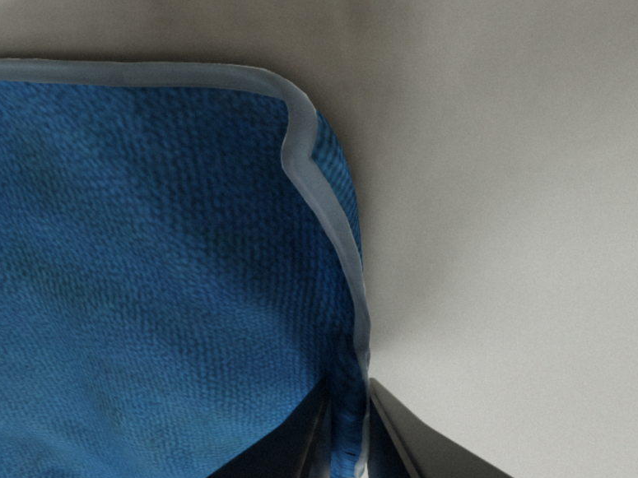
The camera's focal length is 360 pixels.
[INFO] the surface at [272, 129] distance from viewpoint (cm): 6.4
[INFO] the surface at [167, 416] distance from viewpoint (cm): 11.0
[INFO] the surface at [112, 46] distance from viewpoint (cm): 7.0
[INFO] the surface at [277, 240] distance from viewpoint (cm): 7.6
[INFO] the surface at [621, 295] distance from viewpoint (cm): 9.6
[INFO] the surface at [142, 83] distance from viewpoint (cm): 6.0
